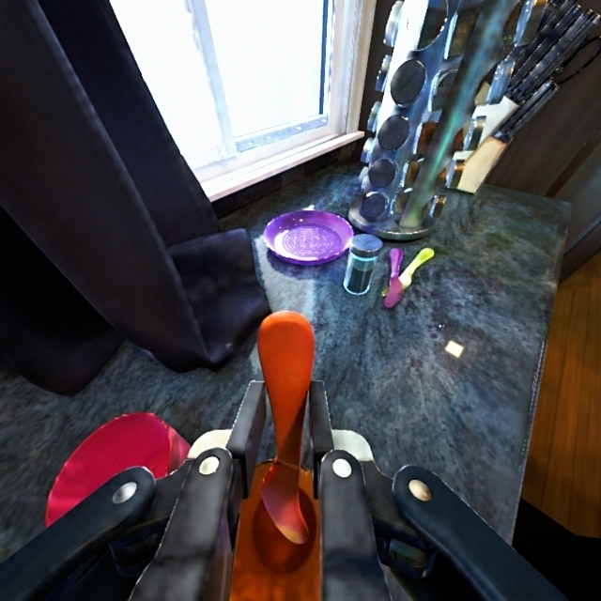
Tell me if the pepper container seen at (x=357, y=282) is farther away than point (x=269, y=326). Yes
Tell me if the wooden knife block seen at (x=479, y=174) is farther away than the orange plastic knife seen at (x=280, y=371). Yes
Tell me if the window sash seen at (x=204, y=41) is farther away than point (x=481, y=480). Yes
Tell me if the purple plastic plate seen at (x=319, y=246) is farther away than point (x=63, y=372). Yes
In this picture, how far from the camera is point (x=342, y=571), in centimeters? Roughly 4 centimeters
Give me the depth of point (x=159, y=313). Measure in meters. Roughly 0.24 meters
